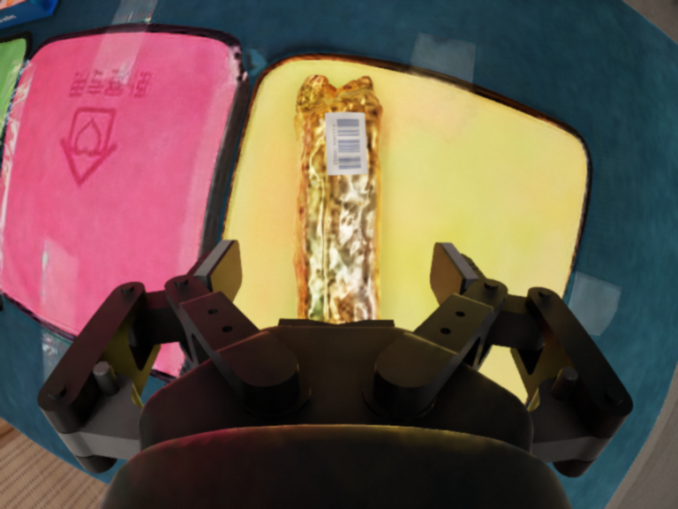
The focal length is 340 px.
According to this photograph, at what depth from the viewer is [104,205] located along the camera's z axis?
248 millimetres

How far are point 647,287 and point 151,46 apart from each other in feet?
1.78

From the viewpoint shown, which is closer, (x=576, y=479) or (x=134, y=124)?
(x=134, y=124)

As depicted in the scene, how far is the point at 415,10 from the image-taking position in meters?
0.24

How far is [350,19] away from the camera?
23.7 centimetres

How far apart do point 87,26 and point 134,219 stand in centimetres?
22.4

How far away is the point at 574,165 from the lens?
9.71 inches

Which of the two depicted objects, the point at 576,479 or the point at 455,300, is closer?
the point at 455,300

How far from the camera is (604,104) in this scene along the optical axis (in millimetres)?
243

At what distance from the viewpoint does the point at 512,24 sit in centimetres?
23.6

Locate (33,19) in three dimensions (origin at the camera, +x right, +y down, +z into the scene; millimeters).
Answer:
(-368, -283, 226)

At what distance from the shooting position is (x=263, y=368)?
0.06 metres

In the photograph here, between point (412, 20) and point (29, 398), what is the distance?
575mm

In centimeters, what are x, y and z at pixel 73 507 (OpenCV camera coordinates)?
(-60.7, 57.8, 46.5)

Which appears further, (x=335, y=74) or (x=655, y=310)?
(x=655, y=310)

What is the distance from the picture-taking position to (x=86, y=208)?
0.814ft

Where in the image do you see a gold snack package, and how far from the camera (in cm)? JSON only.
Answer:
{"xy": [333, 118], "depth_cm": 19.9}

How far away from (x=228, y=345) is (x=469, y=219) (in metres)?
0.23
